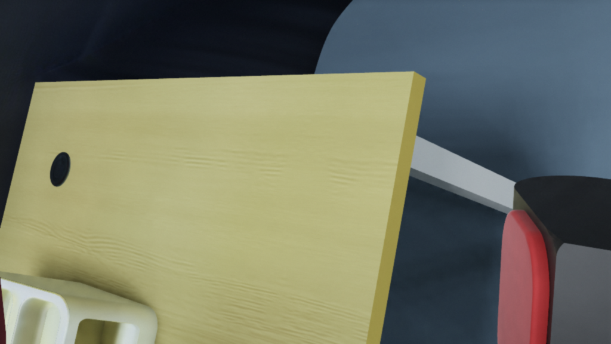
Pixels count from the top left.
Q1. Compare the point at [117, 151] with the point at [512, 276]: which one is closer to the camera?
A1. the point at [512, 276]

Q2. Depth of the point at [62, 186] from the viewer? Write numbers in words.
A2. one thousand one hundred ninety-five millimetres

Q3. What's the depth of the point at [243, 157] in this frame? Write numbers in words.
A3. nine hundred thirty-three millimetres

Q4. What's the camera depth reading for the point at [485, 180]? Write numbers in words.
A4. one thousand thirty millimetres

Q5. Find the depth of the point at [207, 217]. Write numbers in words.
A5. nine hundred fifty-two millimetres

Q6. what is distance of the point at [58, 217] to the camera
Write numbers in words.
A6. one thousand one hundred eighty-two millimetres

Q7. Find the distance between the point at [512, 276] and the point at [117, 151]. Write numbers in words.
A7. one thousand thirty-eight millimetres

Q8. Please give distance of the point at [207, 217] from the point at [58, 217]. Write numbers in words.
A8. three hundred fifty-six millimetres

